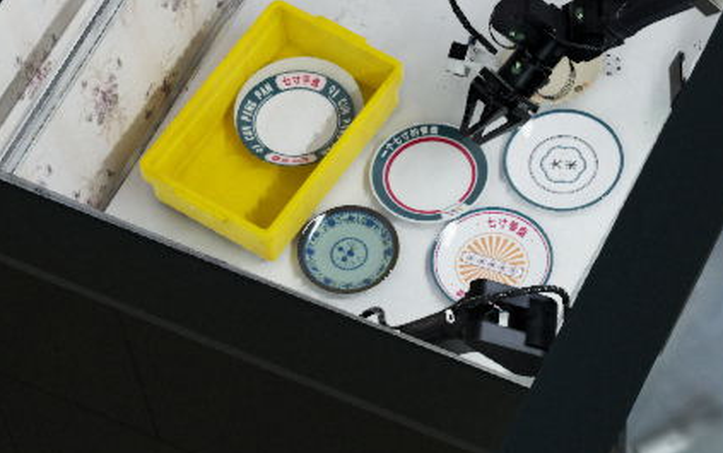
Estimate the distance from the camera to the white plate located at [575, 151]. It's roughly 410 centimeters from the lens.
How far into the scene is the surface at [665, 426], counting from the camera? Depth: 385 centimeters.
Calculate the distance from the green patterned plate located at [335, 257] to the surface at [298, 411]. About 109 centimeters apart.
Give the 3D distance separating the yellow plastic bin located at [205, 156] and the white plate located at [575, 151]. I'd say 57 centimeters.
